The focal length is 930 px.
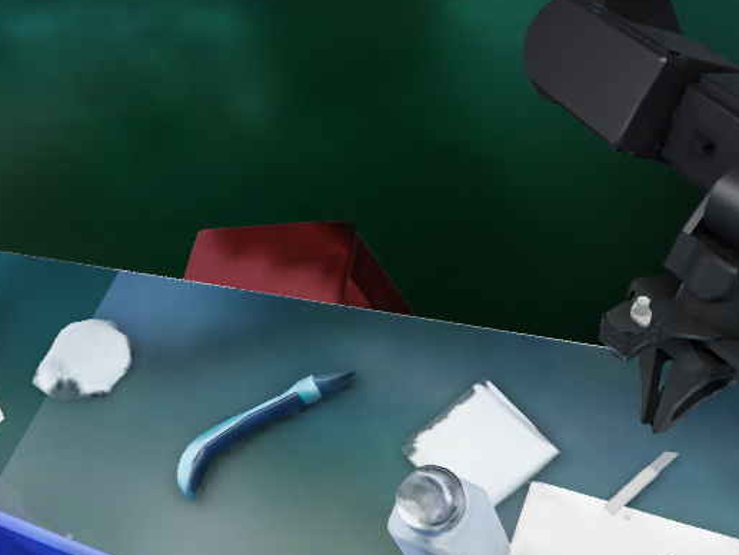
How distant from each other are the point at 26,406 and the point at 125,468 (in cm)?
16.4

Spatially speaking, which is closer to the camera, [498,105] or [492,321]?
[492,321]

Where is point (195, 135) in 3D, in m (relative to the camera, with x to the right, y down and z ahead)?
(-0.457, -0.373, 2.395)

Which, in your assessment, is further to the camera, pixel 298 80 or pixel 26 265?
pixel 298 80

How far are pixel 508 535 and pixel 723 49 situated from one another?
5.217ft

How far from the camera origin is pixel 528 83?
7.087ft

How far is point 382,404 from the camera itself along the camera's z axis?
0.875 metres

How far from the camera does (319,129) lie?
2.270 metres

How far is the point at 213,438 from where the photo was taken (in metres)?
0.874

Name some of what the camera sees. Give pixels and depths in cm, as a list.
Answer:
- folded white cloth (495, 457): 81.0 cm
- white crumpled rag (70, 378): 97.4 cm

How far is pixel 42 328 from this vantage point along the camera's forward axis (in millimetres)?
1057

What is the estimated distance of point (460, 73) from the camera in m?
2.244

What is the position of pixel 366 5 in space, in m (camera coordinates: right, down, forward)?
(-0.009, -0.738, 2.513)

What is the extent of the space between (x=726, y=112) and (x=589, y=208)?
3.992ft

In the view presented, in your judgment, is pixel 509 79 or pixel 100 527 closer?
pixel 100 527

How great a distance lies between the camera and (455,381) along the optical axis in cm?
86.9

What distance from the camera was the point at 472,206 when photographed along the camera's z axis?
1990 millimetres

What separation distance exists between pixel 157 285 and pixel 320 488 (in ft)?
1.103
